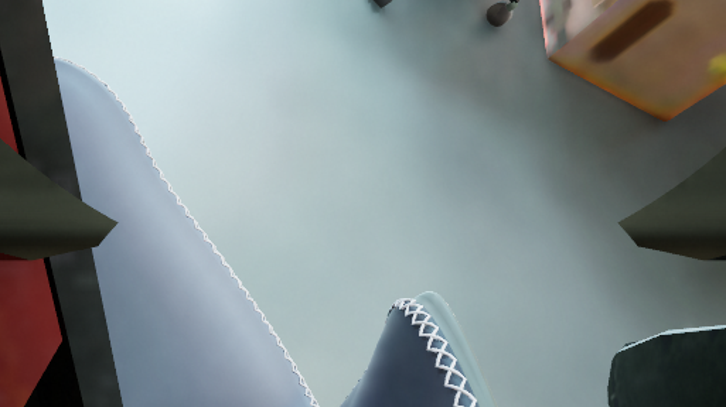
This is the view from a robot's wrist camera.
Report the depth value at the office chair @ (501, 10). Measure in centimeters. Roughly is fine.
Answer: 198
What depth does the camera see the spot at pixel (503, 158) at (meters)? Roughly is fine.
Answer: 1.78
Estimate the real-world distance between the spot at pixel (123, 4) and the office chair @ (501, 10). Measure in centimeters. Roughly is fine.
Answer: 103
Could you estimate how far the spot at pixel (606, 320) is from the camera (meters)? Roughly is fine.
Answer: 1.71
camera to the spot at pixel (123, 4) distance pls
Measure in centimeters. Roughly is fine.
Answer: 137
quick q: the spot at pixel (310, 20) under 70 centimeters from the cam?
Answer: No.
